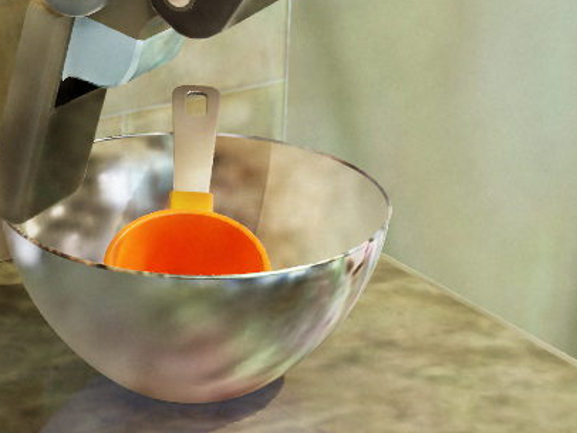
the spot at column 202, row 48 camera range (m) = 0.963
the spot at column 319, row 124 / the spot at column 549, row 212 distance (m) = 0.135
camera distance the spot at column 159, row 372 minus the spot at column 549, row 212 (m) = -0.303
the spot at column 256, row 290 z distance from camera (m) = 0.789
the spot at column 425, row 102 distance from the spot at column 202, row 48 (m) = 0.126
